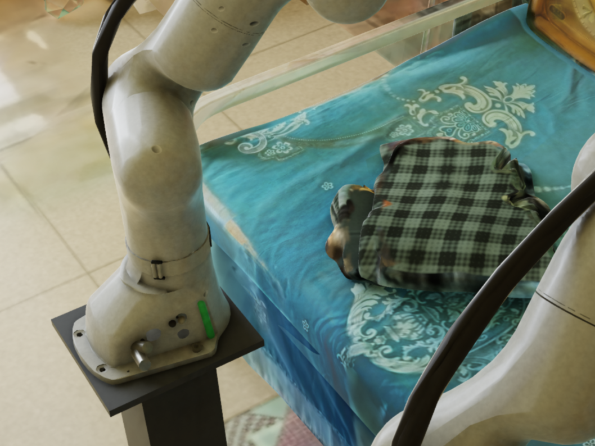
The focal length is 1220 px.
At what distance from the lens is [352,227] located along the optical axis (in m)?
1.851

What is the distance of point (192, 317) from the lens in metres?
1.669

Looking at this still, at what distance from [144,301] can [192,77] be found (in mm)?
349

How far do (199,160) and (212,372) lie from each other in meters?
0.413

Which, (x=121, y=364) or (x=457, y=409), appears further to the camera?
(x=121, y=364)

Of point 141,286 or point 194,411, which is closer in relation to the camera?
point 141,286

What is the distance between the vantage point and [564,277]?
101.4 cm

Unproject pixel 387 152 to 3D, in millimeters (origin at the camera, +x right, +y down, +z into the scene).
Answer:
(147, -115, 1987)

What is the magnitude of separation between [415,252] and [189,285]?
0.337 meters

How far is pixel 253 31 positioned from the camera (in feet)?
4.678

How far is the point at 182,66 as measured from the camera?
1.439 metres

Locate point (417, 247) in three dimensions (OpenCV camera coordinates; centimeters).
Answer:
(17.2, 3.6, 176.2)

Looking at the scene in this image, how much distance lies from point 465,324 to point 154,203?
560mm

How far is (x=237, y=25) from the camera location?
1408 millimetres

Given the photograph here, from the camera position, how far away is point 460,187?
1872mm

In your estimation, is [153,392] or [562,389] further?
[153,392]

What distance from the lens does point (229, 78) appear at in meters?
1.470
